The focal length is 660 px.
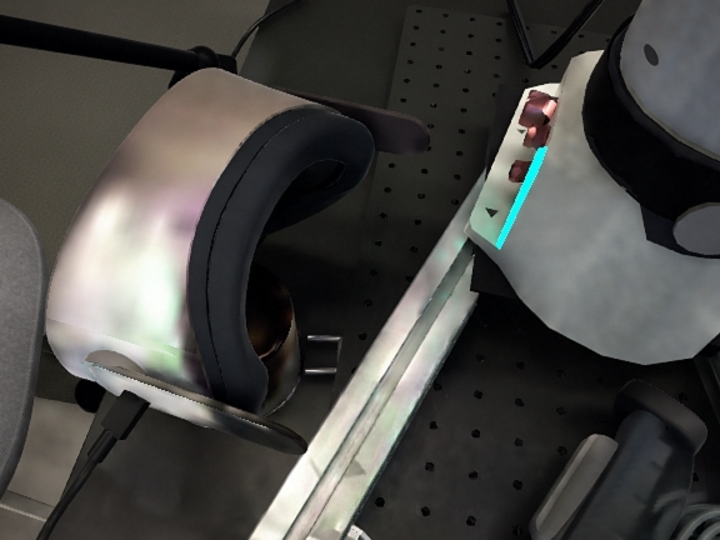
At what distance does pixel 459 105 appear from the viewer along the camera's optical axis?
21.73 inches

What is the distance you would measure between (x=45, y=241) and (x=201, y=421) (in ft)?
3.755

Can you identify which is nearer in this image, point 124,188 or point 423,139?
point 124,188

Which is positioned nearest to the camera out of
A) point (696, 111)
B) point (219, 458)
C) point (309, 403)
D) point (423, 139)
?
point (696, 111)

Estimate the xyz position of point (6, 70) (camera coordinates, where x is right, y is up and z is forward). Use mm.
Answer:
(-840, 475, 1518)

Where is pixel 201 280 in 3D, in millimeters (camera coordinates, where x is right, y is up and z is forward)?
(-64, -4, 263)

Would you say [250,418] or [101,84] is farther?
[101,84]

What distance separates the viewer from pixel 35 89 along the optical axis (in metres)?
1.493

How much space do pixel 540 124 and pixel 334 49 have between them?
25.2cm

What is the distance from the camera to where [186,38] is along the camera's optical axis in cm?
164.2

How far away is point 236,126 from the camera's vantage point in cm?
30.2

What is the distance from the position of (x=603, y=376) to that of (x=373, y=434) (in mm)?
166

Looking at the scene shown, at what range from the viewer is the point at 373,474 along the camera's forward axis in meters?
0.332

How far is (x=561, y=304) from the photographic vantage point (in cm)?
37.7

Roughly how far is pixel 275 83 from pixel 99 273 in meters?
0.346

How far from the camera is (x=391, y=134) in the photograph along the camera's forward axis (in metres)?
0.359

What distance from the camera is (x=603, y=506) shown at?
332 millimetres
